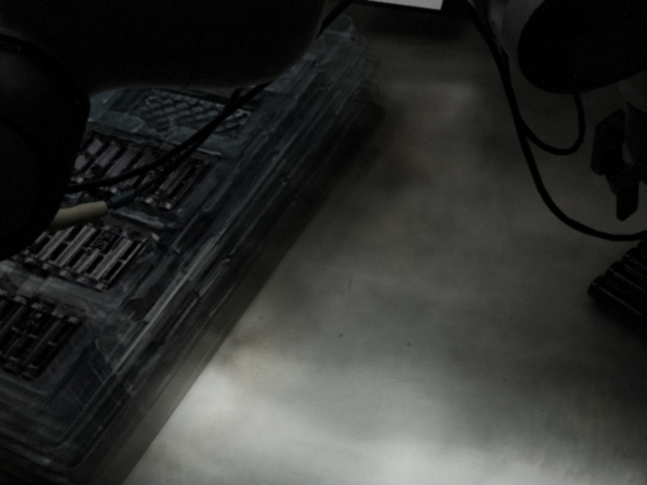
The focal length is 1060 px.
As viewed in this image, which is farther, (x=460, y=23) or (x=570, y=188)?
(x=460, y=23)

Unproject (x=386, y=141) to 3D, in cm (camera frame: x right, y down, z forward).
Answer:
(6.7, -10.8, 113.2)

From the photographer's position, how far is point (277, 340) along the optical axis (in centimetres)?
98.1

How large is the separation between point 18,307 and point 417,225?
38.4 centimetres

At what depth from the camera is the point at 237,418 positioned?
0.931 m

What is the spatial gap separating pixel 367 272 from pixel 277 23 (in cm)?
45.5

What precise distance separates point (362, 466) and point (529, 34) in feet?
1.278

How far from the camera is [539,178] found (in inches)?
30.13

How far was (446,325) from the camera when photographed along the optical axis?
3.120 feet

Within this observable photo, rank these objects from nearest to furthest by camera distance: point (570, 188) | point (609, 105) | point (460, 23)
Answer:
point (570, 188) → point (609, 105) → point (460, 23)

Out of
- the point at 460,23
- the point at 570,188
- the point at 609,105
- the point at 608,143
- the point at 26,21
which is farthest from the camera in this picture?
the point at 460,23

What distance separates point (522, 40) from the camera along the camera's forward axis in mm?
672

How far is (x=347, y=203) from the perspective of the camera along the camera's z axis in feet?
3.549

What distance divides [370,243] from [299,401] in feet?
0.621

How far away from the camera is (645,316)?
0.886m

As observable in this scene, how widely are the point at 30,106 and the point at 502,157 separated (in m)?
0.649

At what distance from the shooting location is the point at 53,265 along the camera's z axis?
0.933 m

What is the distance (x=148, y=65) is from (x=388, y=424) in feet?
1.402

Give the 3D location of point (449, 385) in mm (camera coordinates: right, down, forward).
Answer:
(108, 123, 907)

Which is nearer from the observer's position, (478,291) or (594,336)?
(594,336)

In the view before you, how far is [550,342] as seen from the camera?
3.000 ft

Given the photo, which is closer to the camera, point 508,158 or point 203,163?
point 203,163

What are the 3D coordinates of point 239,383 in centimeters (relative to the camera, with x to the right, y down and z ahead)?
(-7.6, 12.8, 95.7)
